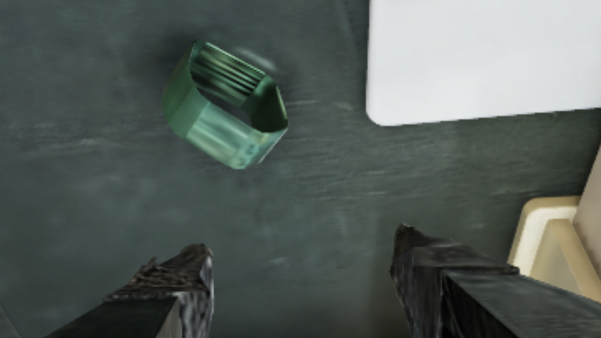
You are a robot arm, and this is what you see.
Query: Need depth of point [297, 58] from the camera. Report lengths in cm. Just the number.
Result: 28.8
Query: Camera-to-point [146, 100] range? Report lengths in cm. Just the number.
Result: 29.4
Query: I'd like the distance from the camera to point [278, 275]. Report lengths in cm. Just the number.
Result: 36.8
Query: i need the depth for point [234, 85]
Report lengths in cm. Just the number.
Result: 29.0
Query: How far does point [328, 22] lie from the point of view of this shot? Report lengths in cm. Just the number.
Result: 27.9
